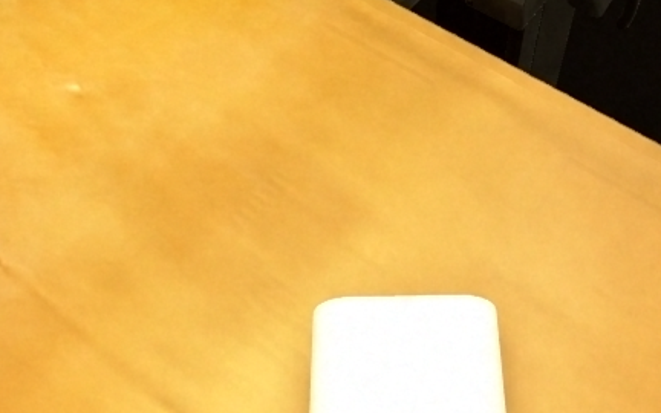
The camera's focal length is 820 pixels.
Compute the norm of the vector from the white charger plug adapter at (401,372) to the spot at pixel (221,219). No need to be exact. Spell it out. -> Eight centimetres.
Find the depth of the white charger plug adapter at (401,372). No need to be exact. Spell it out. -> Seventeen centimetres.
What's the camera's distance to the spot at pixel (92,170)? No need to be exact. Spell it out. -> Twenty-four centimetres.
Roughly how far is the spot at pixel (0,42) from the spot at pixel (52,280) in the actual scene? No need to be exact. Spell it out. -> Nine centimetres.
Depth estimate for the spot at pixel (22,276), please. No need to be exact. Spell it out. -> Twenty-two centimetres.
